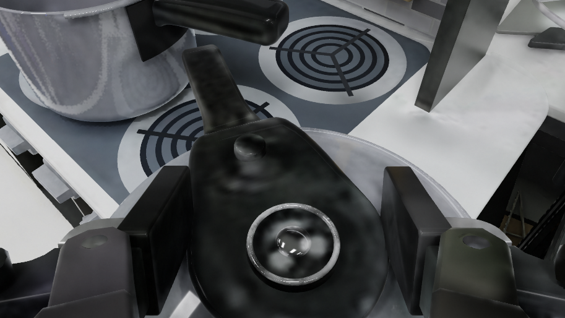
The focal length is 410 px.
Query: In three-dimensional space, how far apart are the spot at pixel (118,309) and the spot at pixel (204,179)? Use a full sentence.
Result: The distance separating the spot at pixel (118,309) and the spot at pixel (204,179) is roughly 8.0 cm.
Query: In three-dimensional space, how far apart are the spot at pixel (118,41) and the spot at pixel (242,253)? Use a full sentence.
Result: The distance separating the spot at pixel (118,41) and the spot at pixel (242,253) is roughly 16.9 cm.
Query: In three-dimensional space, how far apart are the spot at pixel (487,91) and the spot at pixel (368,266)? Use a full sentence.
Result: The distance separating the spot at pixel (487,91) and the spot at pixel (368,266) is roughly 24.1 cm.
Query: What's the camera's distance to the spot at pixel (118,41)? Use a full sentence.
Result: The depth of the spot at pixel (118,41) is 23.0 cm.
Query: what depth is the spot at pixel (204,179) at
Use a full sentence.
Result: In camera coordinates, the spot at pixel (204,179) has a depth of 13.1 cm.
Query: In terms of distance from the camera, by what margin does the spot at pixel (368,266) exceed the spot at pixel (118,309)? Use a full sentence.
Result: The difference in camera distance, the spot at pixel (368,266) minus the spot at pixel (118,309), is 5.8 cm.
